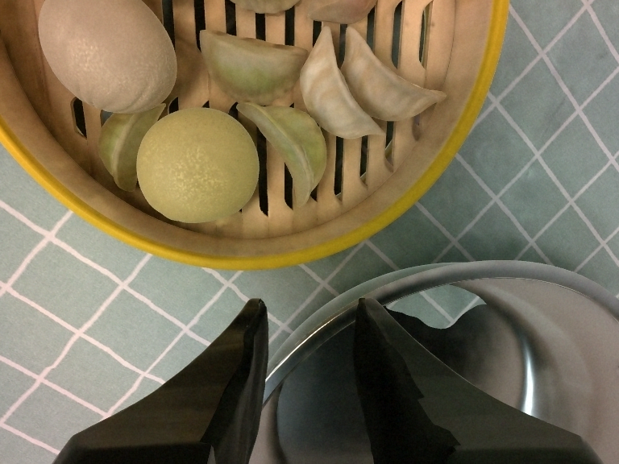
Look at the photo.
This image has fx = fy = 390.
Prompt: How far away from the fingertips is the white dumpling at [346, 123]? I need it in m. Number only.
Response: 0.103

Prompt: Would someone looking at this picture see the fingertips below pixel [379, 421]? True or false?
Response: False

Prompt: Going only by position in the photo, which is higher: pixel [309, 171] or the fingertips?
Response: Pixel [309, 171]

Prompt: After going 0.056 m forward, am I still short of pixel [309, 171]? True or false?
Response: True

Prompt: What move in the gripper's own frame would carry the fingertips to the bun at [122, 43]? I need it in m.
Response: 0.067 left, 0.080 up and 0.052 forward

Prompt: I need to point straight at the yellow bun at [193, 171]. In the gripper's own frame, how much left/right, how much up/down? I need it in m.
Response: 0.048 left and 0.034 up

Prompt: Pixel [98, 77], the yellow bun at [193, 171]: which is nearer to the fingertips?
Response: yellow bun at [193, 171]

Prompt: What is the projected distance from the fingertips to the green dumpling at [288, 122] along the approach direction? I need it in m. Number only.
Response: 0.084

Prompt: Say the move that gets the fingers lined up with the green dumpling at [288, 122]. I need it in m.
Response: 0.011 left and 0.050 up

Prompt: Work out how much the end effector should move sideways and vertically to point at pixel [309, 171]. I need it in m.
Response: 0.001 left and 0.029 up

